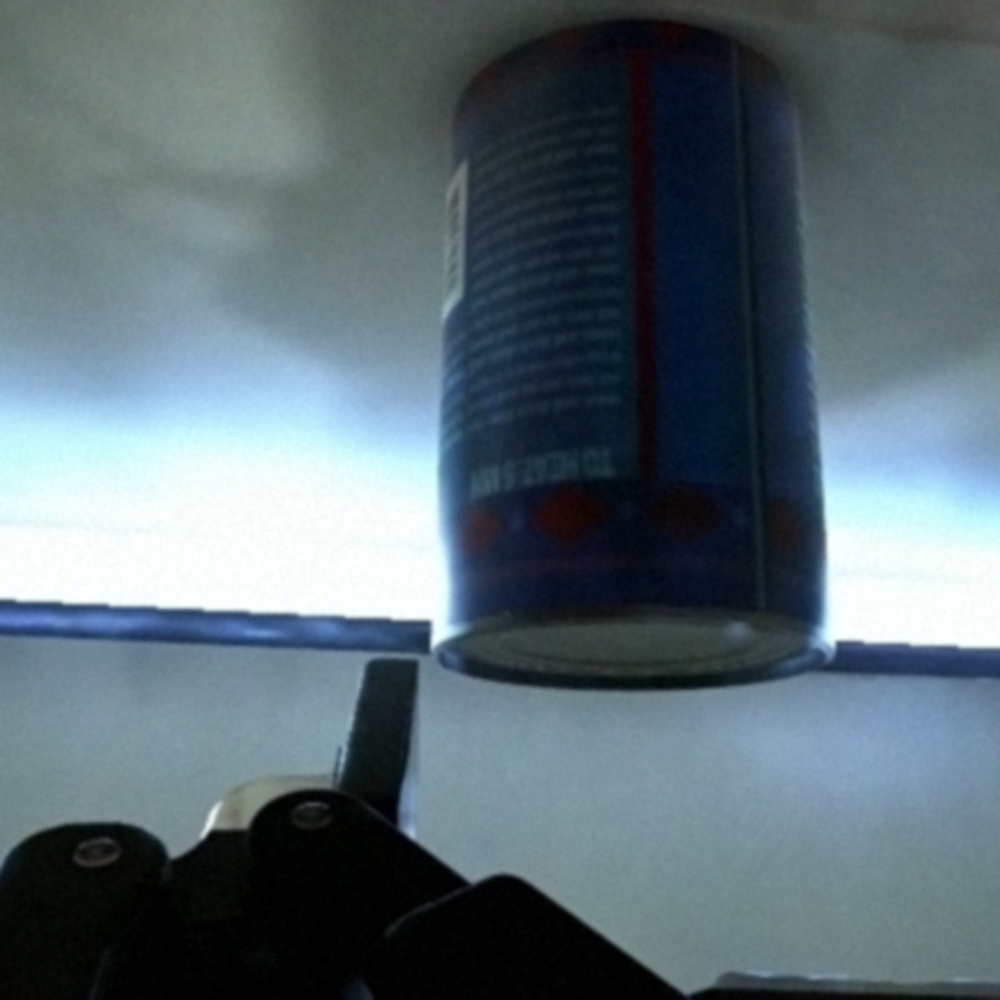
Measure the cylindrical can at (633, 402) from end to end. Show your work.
Actual span: about 13.2 cm
Edges: (633, 18), (633, 692)
Span in the image = 692 - 18 = 674 px
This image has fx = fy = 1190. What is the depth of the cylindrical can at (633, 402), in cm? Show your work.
Depth = focal length * actual span / span in the image = 1190 * 13.2 / 674 = 23.3 cm
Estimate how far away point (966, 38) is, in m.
0.229
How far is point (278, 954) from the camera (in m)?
0.106
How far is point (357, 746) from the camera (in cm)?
12.8
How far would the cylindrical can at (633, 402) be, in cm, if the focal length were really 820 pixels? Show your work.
Depth = focal length * actual span / span in the image = 820 * 13.2 / 674 = 16.1 cm
